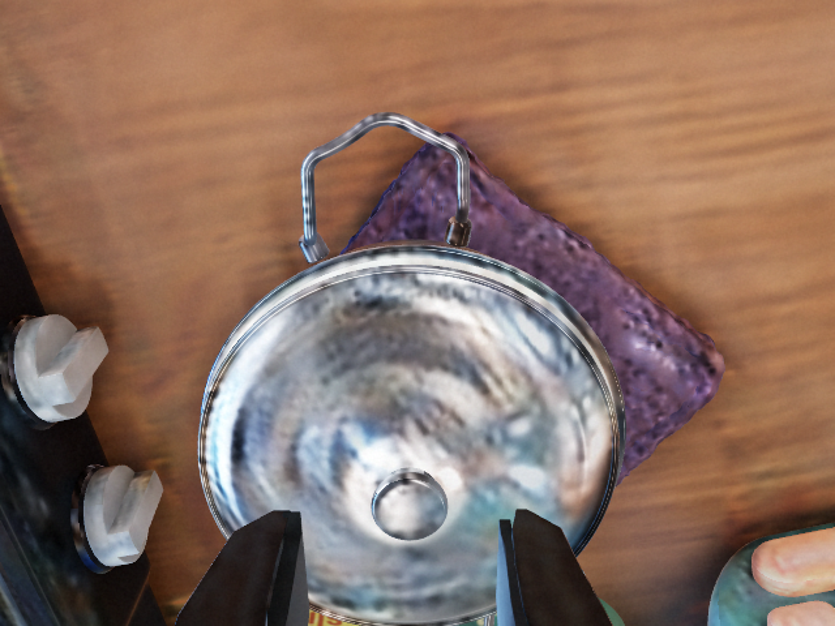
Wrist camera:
Question: The stove knob near x=67, y=385: how wide in centimeters? Digits only.
Answer: 2.0

Question: What is the direct line distance between the stove knob near x=67, y=385 and the silver pot near x=349, y=261 in centimeters? Digits only.
Answer: 8.3

Question: I need to know which is nearer the camera, the silver pot near x=349, y=261 or the stove knob near x=67, y=385.
Answer: silver pot

